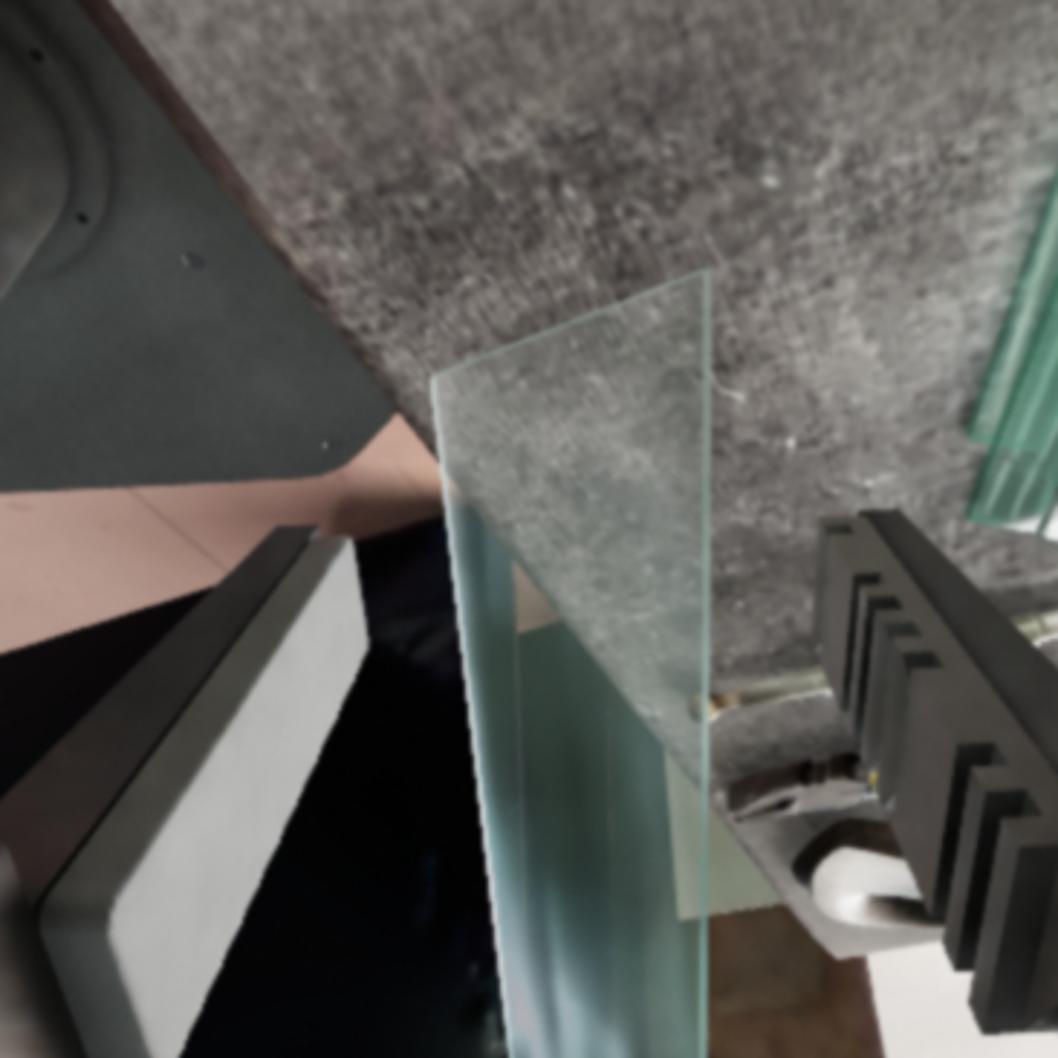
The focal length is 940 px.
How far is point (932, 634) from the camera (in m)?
0.060
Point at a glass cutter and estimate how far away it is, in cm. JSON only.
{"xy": [1056, 622], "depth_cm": 32.5}
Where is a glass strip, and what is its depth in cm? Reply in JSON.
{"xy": [562, 799], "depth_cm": 10.3}
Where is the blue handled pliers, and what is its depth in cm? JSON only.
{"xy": [805, 790], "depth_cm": 40.1}
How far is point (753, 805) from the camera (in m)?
0.409
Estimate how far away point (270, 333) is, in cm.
62.6
